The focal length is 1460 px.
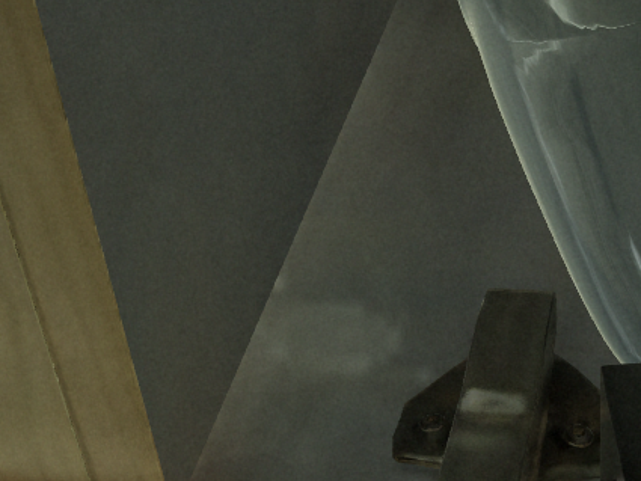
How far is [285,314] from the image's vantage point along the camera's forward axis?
375 millimetres

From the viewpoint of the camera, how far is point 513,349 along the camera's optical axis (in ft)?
1.051

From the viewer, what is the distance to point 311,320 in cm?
37.2

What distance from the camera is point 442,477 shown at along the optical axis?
0.954 ft

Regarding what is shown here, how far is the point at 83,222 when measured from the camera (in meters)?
0.270

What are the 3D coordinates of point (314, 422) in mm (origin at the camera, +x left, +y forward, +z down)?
(1, 340, 42)

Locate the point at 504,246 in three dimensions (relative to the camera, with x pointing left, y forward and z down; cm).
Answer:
(-4.9, 38.7, 0.1)

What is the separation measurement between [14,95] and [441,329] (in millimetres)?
141

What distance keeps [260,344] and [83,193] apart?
0.109 m

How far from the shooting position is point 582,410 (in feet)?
1.086

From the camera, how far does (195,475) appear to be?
331 mm

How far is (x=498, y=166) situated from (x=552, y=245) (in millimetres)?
42

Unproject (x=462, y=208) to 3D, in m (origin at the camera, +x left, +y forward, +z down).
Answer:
(-0.039, 0.404, -0.009)

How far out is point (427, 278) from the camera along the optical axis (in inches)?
14.97

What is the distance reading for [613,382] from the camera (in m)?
0.157
